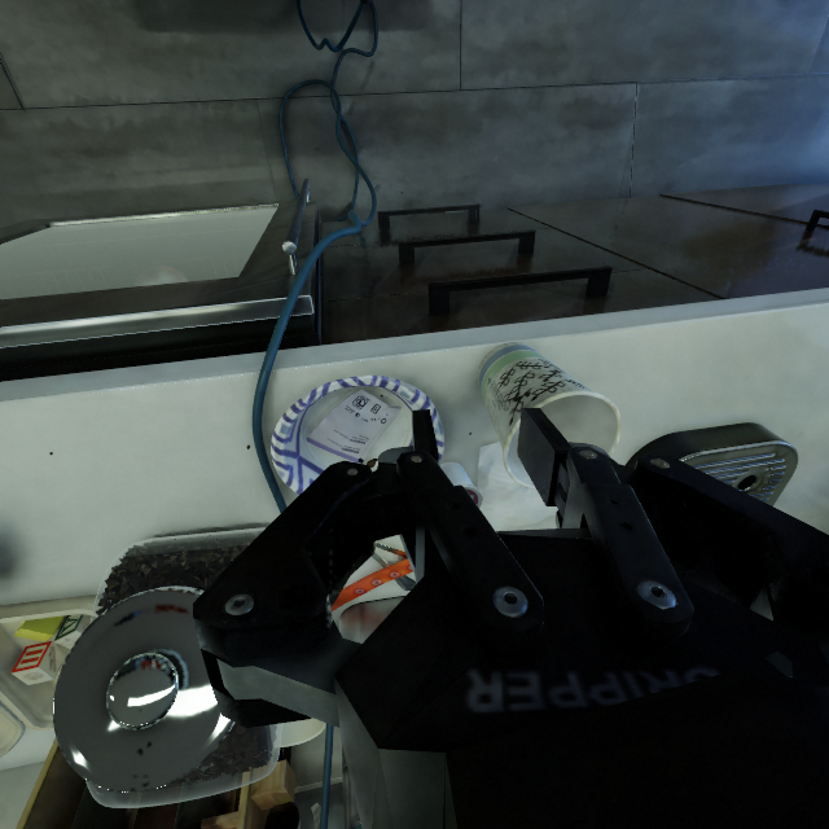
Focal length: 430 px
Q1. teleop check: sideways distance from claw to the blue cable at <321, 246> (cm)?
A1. Left 9.7 centimetres.

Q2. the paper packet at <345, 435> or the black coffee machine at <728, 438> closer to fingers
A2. The paper packet.

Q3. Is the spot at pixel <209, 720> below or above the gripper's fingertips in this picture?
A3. Below.

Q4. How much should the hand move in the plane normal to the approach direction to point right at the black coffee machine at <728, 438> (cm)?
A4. Right 33.9 centimetres, down 13.8 centimetres.

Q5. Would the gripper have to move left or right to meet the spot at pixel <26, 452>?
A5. Left.

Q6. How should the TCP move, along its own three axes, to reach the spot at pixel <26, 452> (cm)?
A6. Left 34.4 centimetres, down 9.8 centimetres, forward 18.0 centimetres.

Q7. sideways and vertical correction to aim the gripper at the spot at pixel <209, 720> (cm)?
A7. Left 16.8 centimetres, down 24.6 centimetres.

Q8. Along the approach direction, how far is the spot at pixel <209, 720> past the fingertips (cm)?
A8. 4.5 centimetres.

